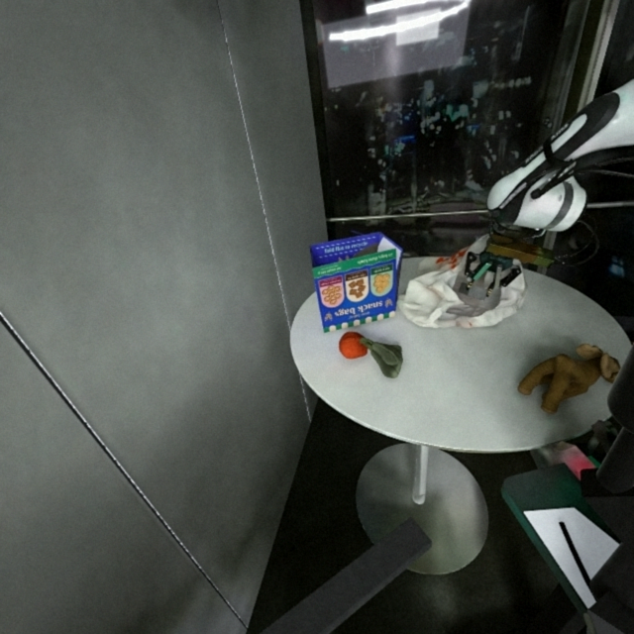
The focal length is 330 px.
How much distance separates the camera from the surface at (x=104, y=327)? Report lengths in mm.
653
What's the distance to the brown plush toy at (x=569, y=373) from the camera position? Report lengths in mm.
658
What depth would a depth sensor at the camera report for the blue box at (x=349, y=292)? Report lengths in mm.
941
Give the depth of the surface at (x=140, y=475) relative to the camera. Report lengths in mm.
749
From the camera's point of view, is the green plush toy at (x=387, y=353) more than 600 mm away? Return a boolean.
True
What is the direct line distance between the surface at (x=176, y=136) and the white papers at (x=594, y=548)? Report lengths in mm.
1150
